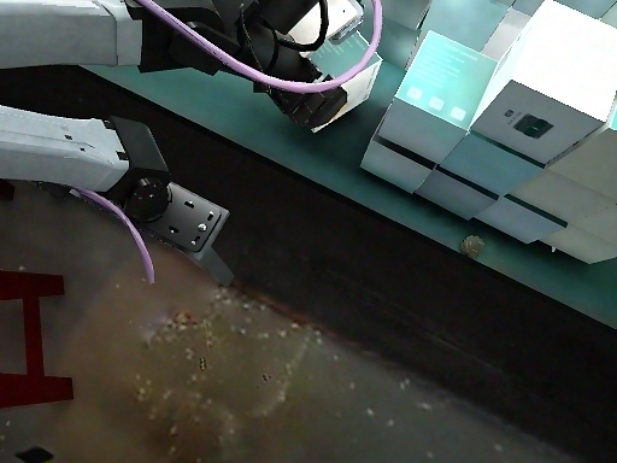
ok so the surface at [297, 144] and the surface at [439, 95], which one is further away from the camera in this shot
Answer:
surface at [297, 144]
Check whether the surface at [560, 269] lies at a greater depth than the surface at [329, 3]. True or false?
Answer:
true
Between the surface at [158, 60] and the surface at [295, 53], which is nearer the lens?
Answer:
surface at [158, 60]
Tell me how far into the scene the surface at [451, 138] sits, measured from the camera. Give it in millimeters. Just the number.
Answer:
461
